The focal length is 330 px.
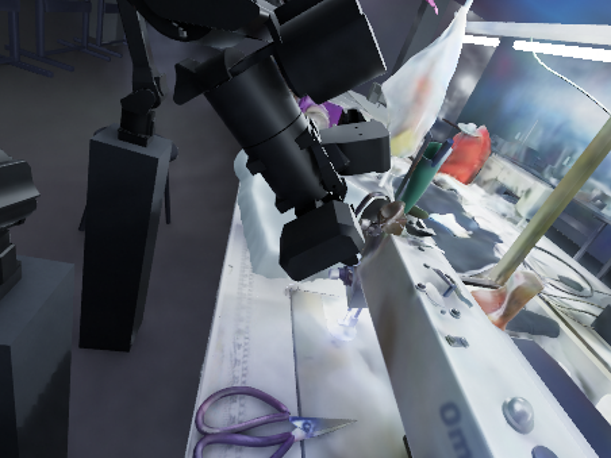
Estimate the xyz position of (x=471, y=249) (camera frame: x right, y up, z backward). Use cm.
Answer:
(55.5, -6.8, -103.6)

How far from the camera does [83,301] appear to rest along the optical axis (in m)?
1.091

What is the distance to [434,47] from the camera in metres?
0.900

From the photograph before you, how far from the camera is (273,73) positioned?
246mm

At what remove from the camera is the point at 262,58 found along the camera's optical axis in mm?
234

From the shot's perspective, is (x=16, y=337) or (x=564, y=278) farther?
(x=564, y=278)

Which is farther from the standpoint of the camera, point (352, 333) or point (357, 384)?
point (352, 333)

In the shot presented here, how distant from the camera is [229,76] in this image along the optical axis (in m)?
0.234

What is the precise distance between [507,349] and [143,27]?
3.011ft

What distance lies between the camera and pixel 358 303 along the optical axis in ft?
1.601

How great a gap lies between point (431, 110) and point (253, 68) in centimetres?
88.5

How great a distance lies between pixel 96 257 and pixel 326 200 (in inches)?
36.75

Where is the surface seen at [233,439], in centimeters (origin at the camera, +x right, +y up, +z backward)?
(-7.2, -22.3, -36.5)

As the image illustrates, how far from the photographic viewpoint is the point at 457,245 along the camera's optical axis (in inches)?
41.13

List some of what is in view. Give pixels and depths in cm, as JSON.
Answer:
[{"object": "pole", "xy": [537, 229], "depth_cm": 77.6}, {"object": "hanging white plastic bag", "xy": [427, 81], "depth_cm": 93.9}, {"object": "purple handled scissors", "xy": [238, 439], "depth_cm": 36.5}]

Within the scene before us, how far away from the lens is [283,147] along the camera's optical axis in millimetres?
260

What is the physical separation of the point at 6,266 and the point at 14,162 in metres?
0.128

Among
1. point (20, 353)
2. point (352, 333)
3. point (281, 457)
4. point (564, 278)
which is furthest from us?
point (564, 278)
